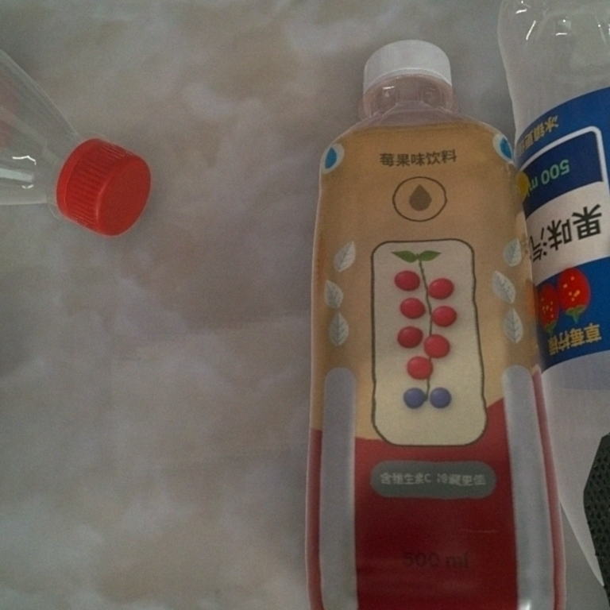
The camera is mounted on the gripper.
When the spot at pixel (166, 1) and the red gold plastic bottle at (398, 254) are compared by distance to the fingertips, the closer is the red gold plastic bottle at (398, 254).
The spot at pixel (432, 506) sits 8.2 cm from the gripper's fingertips.
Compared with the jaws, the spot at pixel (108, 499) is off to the left.
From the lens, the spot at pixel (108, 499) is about 23.3 cm away.
